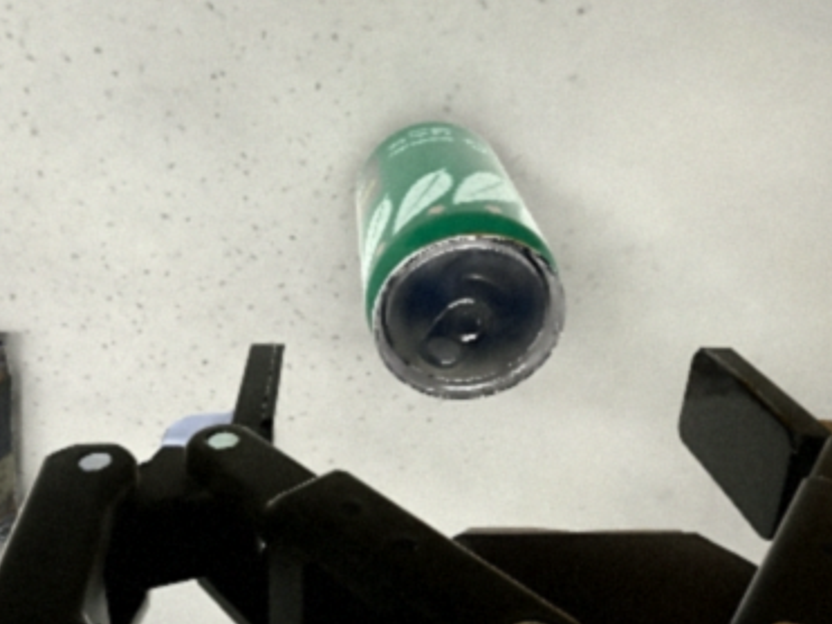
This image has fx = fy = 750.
(1) Quick check: fingertips to the soda can at 465,306, along the approach axis, how far in cm?
Solution: Around 4.0 centimetres forward.
(2) Give the lateral move that would center the gripper on pixel 391,411. (in cm)
Solution: Something like 0.3 centimetres left.
(3) Measured only along the gripper's pointing direction, how far away from the fingertips is pixel 382,111 in cm?
Solution: Close to 13.7 centimetres.
